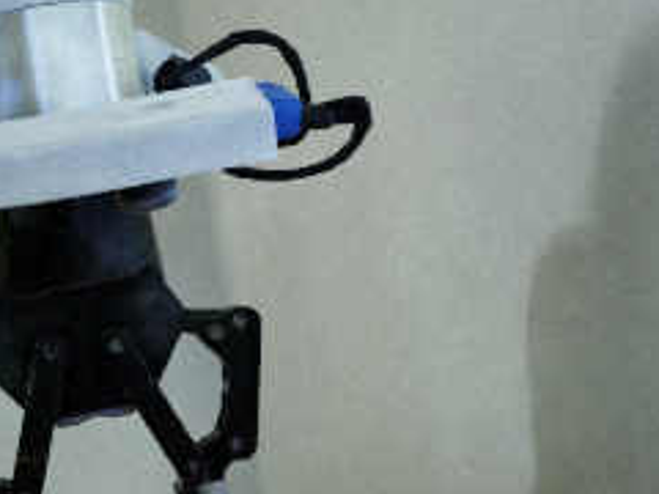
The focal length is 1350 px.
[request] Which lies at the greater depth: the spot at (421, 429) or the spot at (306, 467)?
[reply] the spot at (306, 467)
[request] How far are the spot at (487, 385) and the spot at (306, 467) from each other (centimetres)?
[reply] approx. 41.6 centimeters
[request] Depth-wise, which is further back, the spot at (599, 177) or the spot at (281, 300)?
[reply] the spot at (281, 300)
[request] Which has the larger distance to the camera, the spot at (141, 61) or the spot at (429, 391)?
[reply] the spot at (429, 391)
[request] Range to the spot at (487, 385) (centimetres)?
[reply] approx. 76.4 centimeters
